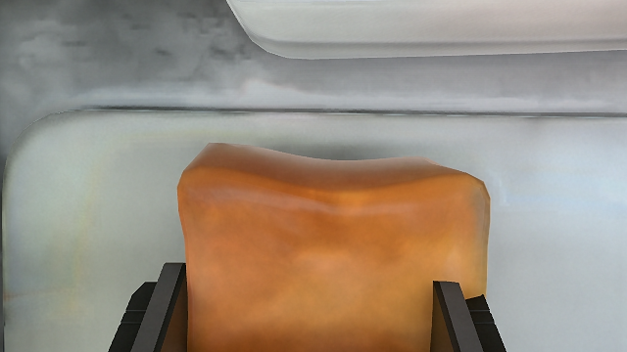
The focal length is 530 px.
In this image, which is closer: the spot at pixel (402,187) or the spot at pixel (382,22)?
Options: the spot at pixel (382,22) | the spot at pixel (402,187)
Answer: the spot at pixel (402,187)
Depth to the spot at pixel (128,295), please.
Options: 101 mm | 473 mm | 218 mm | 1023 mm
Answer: 218 mm
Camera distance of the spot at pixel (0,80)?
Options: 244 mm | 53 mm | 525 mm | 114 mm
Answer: 244 mm
